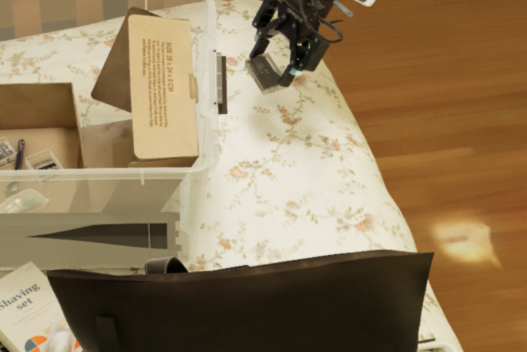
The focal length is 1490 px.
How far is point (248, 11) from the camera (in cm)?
270.8
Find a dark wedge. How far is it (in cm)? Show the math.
Location: (119, 231)
Endpoints: (29, 235), (148, 235)
Apparent size = 148 - 29 = 119 px
Physical size ~ 17.7 cm
Distance = focal length * physical size / apparent size = 1490 * 17.7 / 119 = 221.6 cm
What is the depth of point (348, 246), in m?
2.30
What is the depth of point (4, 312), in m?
2.17
